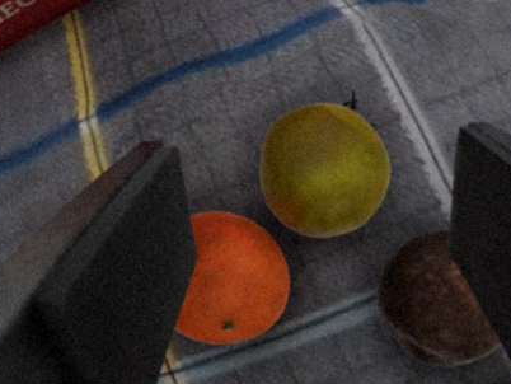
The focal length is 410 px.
From the lens, the green tomato near (345, 172) is about 9.8 centimeters away.
The span of the green tomato near (345, 172) from edge to edge is 3.5 centimeters.
